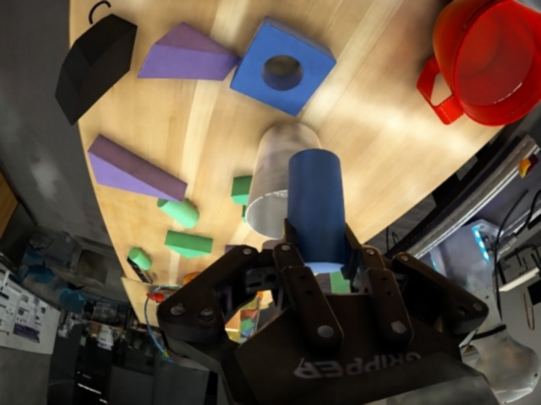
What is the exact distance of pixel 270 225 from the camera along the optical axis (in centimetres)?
30.5

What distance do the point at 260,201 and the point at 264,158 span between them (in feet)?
0.20

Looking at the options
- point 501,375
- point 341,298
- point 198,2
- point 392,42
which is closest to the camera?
point 341,298

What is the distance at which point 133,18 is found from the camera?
18.8 cm

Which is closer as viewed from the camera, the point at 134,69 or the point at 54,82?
the point at 134,69

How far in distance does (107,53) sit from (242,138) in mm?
199

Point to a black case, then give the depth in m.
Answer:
(86, 59), 0.147 m

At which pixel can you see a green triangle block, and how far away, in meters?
[197,246], 0.533 meters

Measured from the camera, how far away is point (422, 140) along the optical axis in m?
0.31

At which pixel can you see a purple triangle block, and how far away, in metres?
(106, 168), 0.318 metres

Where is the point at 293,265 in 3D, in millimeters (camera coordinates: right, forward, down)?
(10, 108, 27)

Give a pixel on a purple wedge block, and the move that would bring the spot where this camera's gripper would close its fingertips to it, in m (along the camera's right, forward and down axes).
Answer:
(175,53), offset (-0.108, 0.009, -0.145)

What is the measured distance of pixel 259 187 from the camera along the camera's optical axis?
0.805 ft

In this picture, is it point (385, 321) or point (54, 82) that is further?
point (54, 82)

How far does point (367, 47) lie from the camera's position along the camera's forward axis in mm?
218

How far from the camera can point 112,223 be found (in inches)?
20.65

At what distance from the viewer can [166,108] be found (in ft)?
0.94

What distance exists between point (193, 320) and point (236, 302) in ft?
0.14

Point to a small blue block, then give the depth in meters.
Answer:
(317, 247), 0.137 meters

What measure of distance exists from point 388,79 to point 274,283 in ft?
0.84

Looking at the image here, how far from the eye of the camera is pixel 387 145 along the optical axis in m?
0.33

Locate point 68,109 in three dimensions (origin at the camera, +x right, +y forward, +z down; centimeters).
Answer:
(-16.5, 15.3, -7.7)
